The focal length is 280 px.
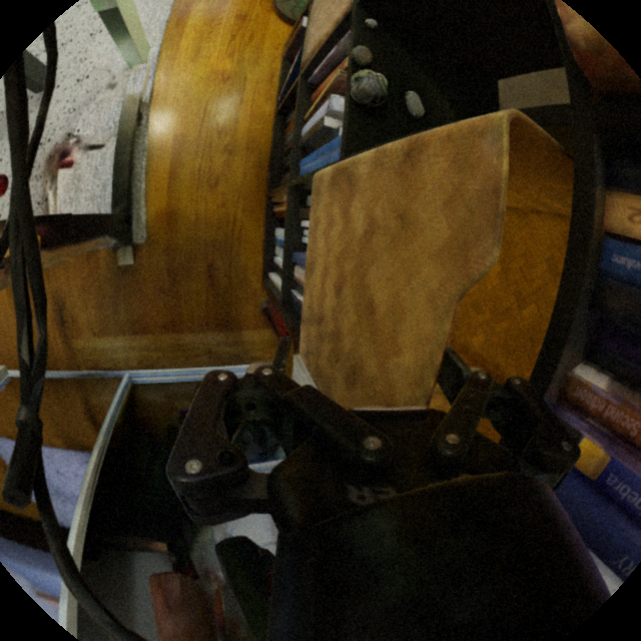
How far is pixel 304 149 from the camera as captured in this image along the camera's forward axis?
2.143 ft

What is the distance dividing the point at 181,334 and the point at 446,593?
4.080 feet

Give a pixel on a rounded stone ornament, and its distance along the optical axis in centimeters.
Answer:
[369,83], 29.6 centimeters

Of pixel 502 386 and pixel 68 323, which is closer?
pixel 502 386

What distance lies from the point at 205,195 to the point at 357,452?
43.74 inches

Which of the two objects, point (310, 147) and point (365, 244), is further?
point (310, 147)

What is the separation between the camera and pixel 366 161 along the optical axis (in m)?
0.216

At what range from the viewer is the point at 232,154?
910mm

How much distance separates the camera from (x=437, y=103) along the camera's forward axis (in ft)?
1.228

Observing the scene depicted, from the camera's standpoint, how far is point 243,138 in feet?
2.947

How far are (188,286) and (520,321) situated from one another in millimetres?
1108

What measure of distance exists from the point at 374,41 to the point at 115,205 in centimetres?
95.4

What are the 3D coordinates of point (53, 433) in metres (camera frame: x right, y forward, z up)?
(-0.964, 0.603, -0.407)

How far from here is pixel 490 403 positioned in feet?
0.362

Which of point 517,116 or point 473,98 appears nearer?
point 517,116

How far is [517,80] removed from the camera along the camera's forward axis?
0.349 metres

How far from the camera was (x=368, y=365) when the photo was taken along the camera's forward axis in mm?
233

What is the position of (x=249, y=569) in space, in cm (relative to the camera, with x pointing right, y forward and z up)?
(-17.6, 47.5, -62.1)
